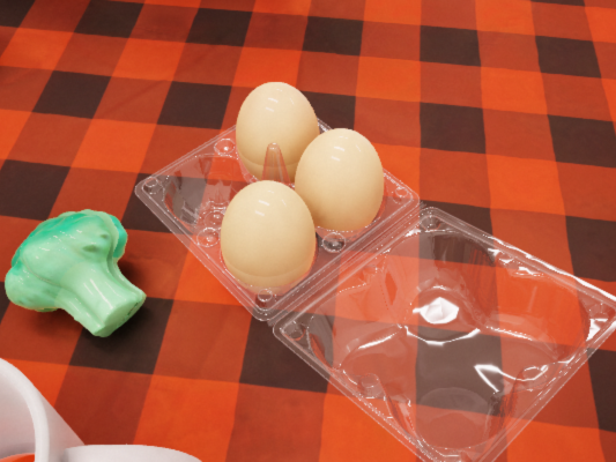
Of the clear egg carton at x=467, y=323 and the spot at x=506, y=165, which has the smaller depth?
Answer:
The clear egg carton at x=467, y=323
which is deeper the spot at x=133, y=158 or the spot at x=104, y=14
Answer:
The spot at x=104, y=14
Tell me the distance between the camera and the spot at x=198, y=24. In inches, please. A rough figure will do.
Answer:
~18 inches
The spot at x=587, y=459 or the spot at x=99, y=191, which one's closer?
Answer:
The spot at x=587, y=459
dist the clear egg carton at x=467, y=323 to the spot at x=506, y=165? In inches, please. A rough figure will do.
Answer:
~5 inches
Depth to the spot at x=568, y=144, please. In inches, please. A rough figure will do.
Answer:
~15 inches
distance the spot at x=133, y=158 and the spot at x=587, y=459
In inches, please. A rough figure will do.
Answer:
~11 inches
